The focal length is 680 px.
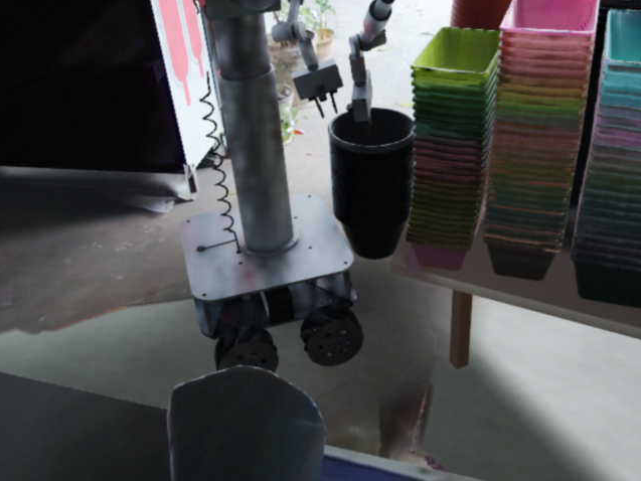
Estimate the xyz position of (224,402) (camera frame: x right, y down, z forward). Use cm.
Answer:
(-18.0, 30.5, 127.9)

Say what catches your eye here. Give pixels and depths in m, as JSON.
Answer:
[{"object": "potted plant", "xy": [325, 0], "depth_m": 3.931}, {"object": "green basket", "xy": [435, 58], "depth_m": 1.538}]

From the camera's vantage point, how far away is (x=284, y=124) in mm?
3349

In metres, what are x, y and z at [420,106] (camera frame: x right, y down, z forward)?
(0.210, -0.284, 1.433)

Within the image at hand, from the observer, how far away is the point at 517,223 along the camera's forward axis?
59.90 inches

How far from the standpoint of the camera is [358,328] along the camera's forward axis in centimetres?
200.0

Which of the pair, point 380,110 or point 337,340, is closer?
point 337,340

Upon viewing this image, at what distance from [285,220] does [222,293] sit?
11.68 inches

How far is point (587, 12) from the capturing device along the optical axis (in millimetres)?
1454

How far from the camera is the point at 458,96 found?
54.61 inches

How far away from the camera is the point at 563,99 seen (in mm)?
1330

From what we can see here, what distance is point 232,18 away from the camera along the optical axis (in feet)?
5.56

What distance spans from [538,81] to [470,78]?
13.2 centimetres

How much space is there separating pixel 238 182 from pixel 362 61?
50.2 centimetres

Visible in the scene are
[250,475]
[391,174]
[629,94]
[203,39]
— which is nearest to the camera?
[250,475]

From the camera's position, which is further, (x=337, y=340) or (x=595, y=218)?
(x=337, y=340)

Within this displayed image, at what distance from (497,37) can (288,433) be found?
3.255 feet

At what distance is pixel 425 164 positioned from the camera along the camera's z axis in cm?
150.1
